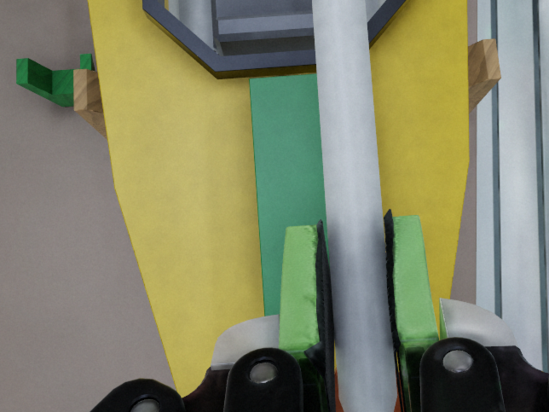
the rack at <44, 81> left-right relation to gripper: left
the rack at <44, 81> forward offset from the fingertips along the gripper's pointing direction: 18.4 cm
